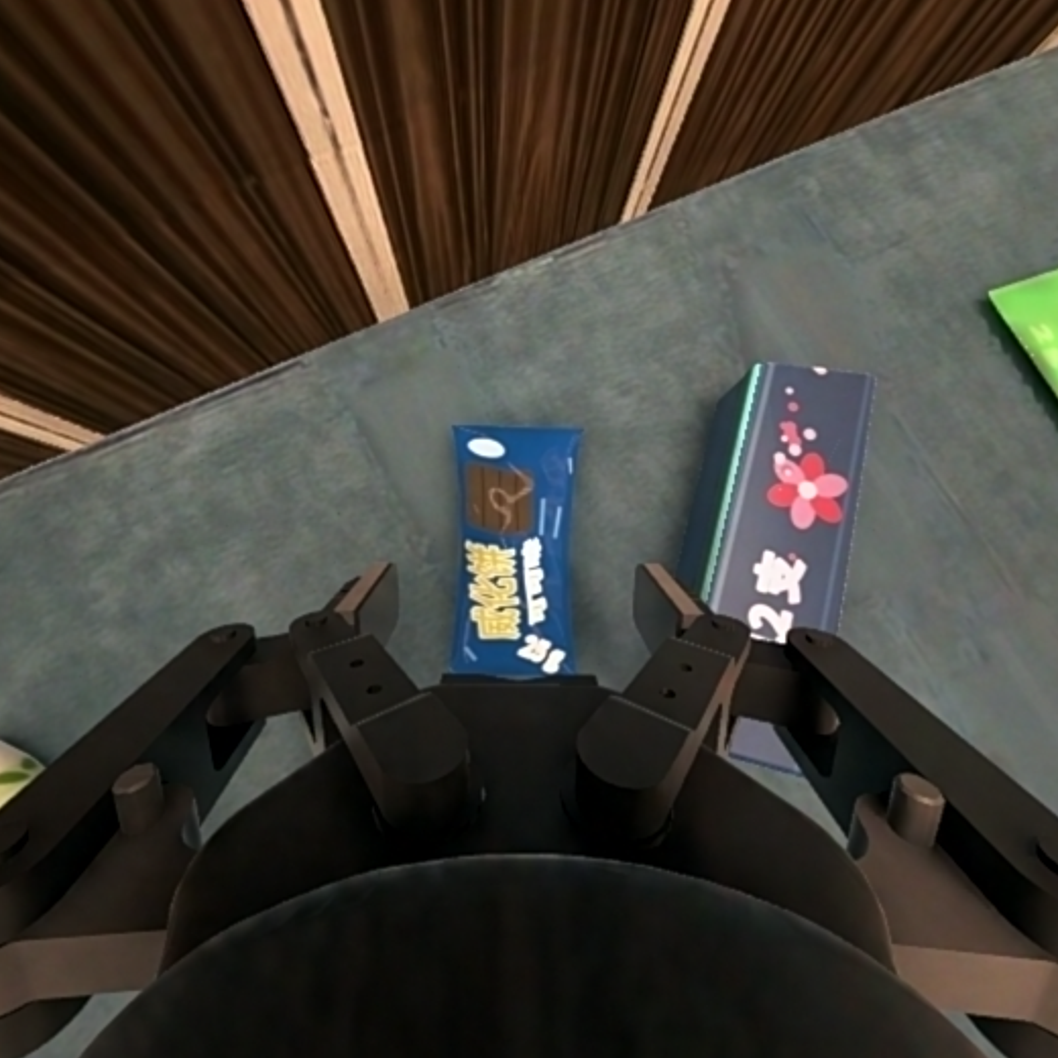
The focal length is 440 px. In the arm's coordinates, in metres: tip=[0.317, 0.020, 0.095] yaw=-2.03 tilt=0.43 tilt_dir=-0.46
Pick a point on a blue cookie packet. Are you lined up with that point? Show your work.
Blue cookie packet: at (497, 550)
Where the gripper would land: (515, 584)
Error right in the picture: about -0.008 m
Error up in the picture: about 0.013 m
Picture right, in the arm's axes = (cos(yaw), sin(yaw)) = (cos(-2.03), sin(-2.03)) = (-0.443, -0.896)
Picture up, in the arm's axes = (-sin(yaw), cos(yaw)) = (0.896, -0.443)
Move = error right * picture right + error up * picture up = -0.008 * (-0.443, -0.896) + 0.013 * (0.896, -0.443) = (0.015, 0.001) m
New position = tip + move = (0.317, 0.020) + (0.015, 0.001) = (0.332, 0.021) m
Length of the move = sqrt(0.015^2 + 0.001^2) = 0.015 m
Lined up (within 0.02 m)? 0.015 < 0.02, so yes
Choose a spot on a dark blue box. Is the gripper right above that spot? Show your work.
Dark blue box: at (715, 442)
Where the gripper would land: (515, 584)
Error right in the picture: about 0.095 m
Error up in the picture: about 0.067 m
Picture right, in the arm's axes = (cos(yaw), sin(yaw)) = (cos(-2.03), sin(-2.03)) = (-0.443, -0.896)
Picture up, in the arm's axes = (-sin(yaw), cos(yaw)) = (0.896, -0.443)
Move = error right * picture right + error up * picture up = 0.095 * (-0.443, -0.896) + 0.067 * (0.896, -0.443) = (0.018, -0.115) m
New position = tip + move = (0.317, 0.020) + (0.018, -0.115) = (0.335, -0.095) m
Length of the move = sqrt(0.018^2 + (-0.115)^2) = 0.116 m
Lined up (within 0.02 m)? 0.116 >= 0.02, so no
